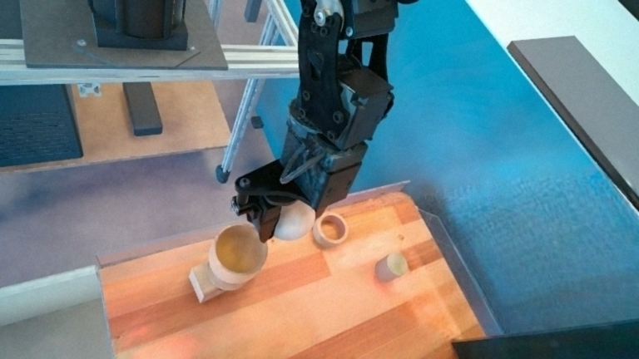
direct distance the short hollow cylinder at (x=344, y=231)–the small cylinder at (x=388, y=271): 6.9 cm
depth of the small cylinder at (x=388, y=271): 41.7 cm
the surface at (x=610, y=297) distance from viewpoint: 40.2 cm
